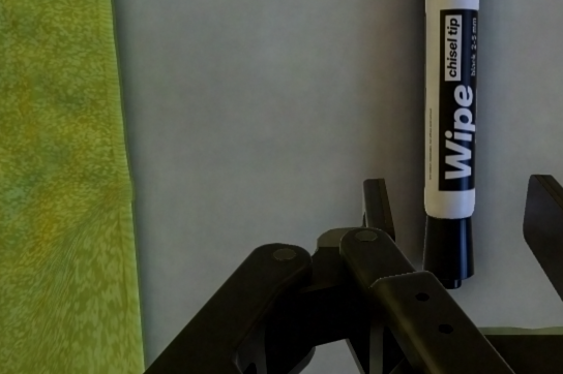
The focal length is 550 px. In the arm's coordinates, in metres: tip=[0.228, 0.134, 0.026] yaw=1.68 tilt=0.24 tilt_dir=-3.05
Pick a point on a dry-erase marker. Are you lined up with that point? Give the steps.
Dry-erase marker: at (449, 66)
Going straight down, the gripper lands at: (437, 186)
Gap right in the image: about 0.004 m
Gap up in the image: about 0.042 m
Image right, in the arm's axes = (cos(yaw), sin(yaw)) = (cos(1.68), sin(1.68)) = (-0.109, 0.994)
Image up, in the arm's axes = (-sin(yaw), cos(yaw)) = (-0.994, -0.109)
Move = gap right * image right + gap up * image up = 0.004 * (-0.109, 0.994) + 0.042 * (-0.994, -0.109) = (-0.042, -0.001) m
New position = tip + move = (0.228, 0.134) + (-0.042, -0.001) = (0.186, 0.133) m
Distance to move = sqrt((-0.042)^2 + (-0.001)^2) = 0.042 m
Lined up (within 0.02 m)? 0.042 >= 0.02, so no
